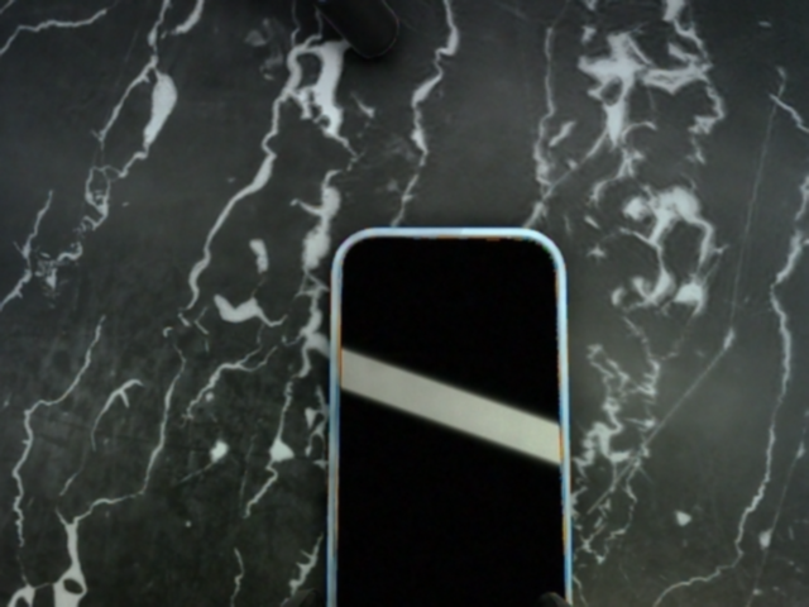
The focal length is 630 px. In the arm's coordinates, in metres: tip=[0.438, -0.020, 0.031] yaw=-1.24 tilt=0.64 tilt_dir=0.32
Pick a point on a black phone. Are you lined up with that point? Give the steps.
Black phone: pixel (408, 483)
Spot straight below the gripper: (426, 503)
Offset right in the image ≈ -0.004 m
Offset up in the image ≈ 0.006 m
Image right, in the arm's axes = (cos(yaw), sin(yaw)) = (cos(-1.24), sin(-1.24)) = (0.325, -0.946)
Image up, in the arm's axes = (-sin(yaw), cos(yaw)) = (0.946, 0.325)
Move = offset right * image right + offset up * image up = -0.004 * (0.325, -0.946) + 0.006 * (0.946, 0.325) = (0.004, 0.006) m
Goal = tip + move = (0.438, -0.020) + (0.004, 0.006) = (0.442, -0.014) m
Length of the move = sqrt(0.004^2 + 0.006^2) = 0.007 m
Lined up (within 0.02 m)? 0.007 < 0.02, so yes
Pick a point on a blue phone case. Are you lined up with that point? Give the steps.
Blue phone case: pixel (359, 234)
Spot straight below the gripper: (426, 503)
Offset right in the image ≈ -0.021 m
Offset up in the image ≈ 0.083 m
Image right, in the arm's axes = (cos(yaw), sin(yaw)) = (cos(-1.24), sin(-1.24)) = (0.325, -0.946)
Image up, in the arm's axes = (-sin(yaw), cos(yaw)) = (0.946, 0.325)
Move = offset right * image right + offset up * image up = -0.021 * (0.325, -0.946) + 0.083 * (0.946, 0.325) = (0.072, 0.047) m
Goal = tip + move = (0.438, -0.020) + (0.072, 0.047) = (0.510, 0.027) m
Length of the move = sqrt(0.072^2 + 0.047^2) = 0.086 m
Lined up (within 0.02 m)? 0.086 >= 0.02, so no
